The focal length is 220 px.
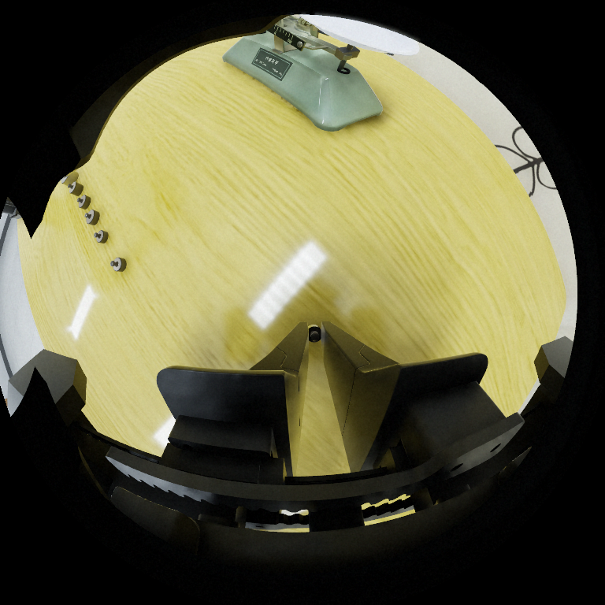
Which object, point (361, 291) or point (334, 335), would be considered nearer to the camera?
point (334, 335)

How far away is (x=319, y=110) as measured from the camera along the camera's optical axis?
0.119 metres

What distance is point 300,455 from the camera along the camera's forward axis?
0.470 feet

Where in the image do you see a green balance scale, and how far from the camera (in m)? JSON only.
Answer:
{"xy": [319, 62], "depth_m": 0.096}

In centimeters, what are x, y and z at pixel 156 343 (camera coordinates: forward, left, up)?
(13.7, 11.1, -3.1)

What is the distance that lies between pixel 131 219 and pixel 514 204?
15.03 inches

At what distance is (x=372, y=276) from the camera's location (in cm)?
13.9

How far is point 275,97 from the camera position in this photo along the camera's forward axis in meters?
0.130

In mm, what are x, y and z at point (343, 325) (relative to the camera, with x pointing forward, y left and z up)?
(140, -27, -15)

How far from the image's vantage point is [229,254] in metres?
0.136

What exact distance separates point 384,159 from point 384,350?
146 mm

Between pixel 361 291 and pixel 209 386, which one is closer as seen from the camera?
pixel 209 386

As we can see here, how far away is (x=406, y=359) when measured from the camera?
14.2cm

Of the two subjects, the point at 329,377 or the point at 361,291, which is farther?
the point at 361,291

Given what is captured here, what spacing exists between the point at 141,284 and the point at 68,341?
0.145m

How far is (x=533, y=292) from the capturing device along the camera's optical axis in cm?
14.5

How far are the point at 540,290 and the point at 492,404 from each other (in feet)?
0.888

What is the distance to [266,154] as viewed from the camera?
0.437ft
